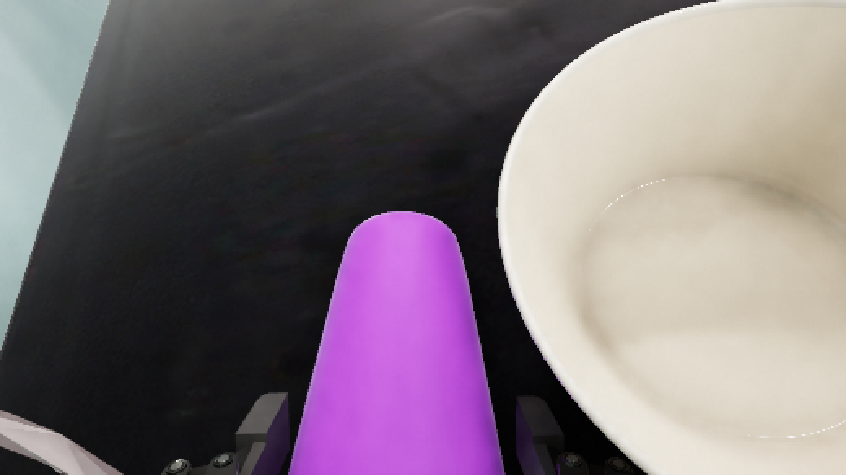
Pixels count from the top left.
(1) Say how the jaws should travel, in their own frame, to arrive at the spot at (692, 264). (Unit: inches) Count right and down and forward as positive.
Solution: +4.0, -1.8, +0.7
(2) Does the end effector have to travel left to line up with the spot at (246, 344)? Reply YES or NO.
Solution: YES.
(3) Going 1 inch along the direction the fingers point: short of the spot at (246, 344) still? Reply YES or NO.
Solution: YES.
